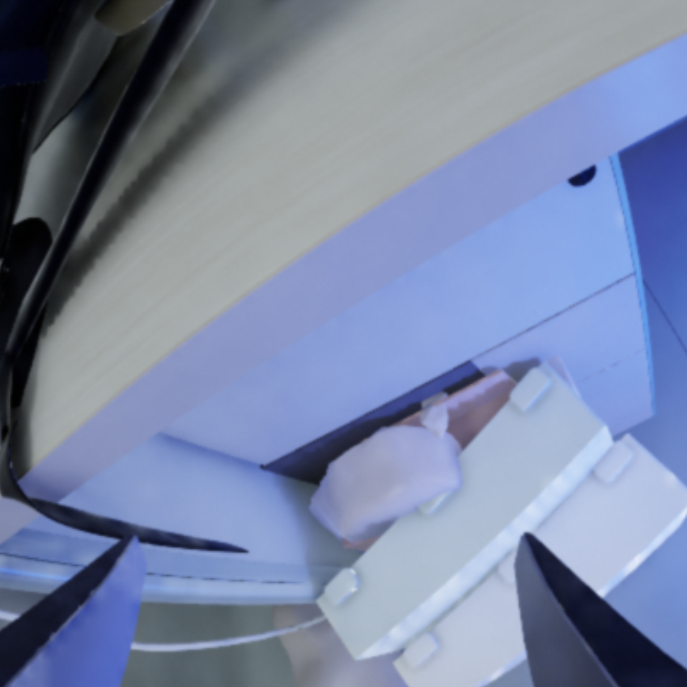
At what distance from the camera does pixel (475, 106) appear in inches? Roughly is fine. Say it as you would aloud.
Answer: Four inches
Quick check: how far is pixel (201, 682) from pixel (337, 337) in inches? Roughly is fine. Say it as you would aloud.
Answer: Forty-one inches
Okay, pixel (679, 274) versus pixel (337, 337): which one's closer to the camera?
Answer: Pixel (337, 337)
Need depth of pixel (34, 383) from the camera. (Unit: inches) Roughly is fine. Say it as you would aloud.
Answer: Eight inches
How far does pixel (679, 274) sit from pixel (475, 106) in inches? Roughly is fine. Say it as you would aloud.
Answer: Thirty-three inches
which one is more distant pixel (545, 665) or pixel (201, 682)
Answer: Pixel (201, 682)
